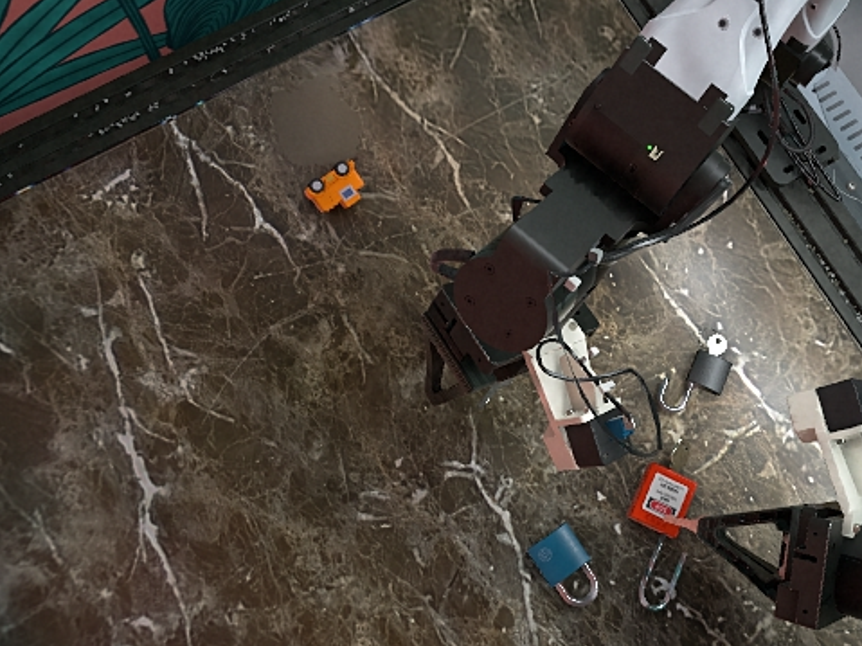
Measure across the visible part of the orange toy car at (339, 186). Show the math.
Physical span ≈ 4.3 cm
Edge pixels: (315, 204), (358, 174)
Span in pixels = √((358 - 315)² + (204 - 174)²) = 52 px
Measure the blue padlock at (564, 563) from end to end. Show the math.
Physical span ≈ 6.0 cm
Edge pixels: (546, 536), (590, 602)
Span in pixels = √((590 - 546)² + (602 - 536)²) = 79 px
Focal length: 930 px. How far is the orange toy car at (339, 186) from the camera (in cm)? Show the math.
Distance = focal length · physical span / span in pixels = 930 · 4.3 / 52 = 76.9 cm
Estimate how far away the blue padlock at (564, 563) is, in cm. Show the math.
Distance = focal length · physical span / span in pixels = 930 · 6.0 / 79 = 70.6 cm
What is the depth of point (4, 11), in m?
0.716
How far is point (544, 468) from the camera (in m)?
0.748
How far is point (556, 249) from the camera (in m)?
0.463
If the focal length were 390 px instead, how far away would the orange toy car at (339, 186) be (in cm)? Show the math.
Distance = focal length · physical span / span in pixels = 390 · 4.3 / 52 = 32.2 cm
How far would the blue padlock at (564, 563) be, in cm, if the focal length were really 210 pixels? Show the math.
Distance = focal length · physical span / span in pixels = 210 · 6.0 / 79 = 15.9 cm
